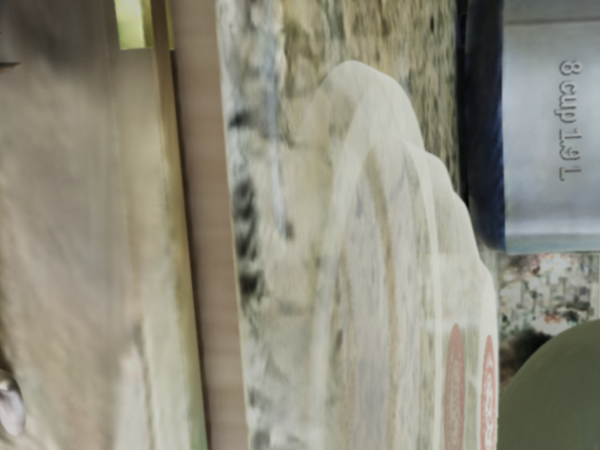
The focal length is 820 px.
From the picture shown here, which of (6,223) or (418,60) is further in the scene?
(418,60)

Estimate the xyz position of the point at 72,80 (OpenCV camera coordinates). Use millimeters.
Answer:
(-71, -45, 259)

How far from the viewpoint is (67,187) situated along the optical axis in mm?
267

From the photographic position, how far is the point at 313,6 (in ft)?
0.731

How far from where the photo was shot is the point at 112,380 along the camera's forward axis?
0.274m

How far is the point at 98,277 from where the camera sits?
0.269 metres

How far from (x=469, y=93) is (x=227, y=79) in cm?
31.2

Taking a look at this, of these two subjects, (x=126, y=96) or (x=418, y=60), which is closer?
(x=126, y=96)

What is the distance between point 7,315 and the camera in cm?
28.3

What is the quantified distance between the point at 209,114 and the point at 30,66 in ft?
0.189

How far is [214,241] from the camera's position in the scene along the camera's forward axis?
280 millimetres

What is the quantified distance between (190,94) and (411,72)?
12.3 cm

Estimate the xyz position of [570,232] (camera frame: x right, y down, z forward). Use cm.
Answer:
(17.5, 0.5, 52.0)

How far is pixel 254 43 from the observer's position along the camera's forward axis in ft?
0.722

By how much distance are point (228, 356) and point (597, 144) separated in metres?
0.304

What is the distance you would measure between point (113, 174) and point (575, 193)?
1.097ft

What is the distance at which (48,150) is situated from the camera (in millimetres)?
266

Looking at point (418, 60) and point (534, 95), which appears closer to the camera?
point (418, 60)

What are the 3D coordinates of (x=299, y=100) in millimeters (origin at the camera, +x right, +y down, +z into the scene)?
(0, -34, 223)

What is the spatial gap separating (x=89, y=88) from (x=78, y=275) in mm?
61

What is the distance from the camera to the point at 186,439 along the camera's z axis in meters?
0.277

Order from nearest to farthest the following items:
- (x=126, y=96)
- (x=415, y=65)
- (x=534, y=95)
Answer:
(x=126, y=96) → (x=415, y=65) → (x=534, y=95)

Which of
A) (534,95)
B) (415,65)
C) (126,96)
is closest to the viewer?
(126,96)
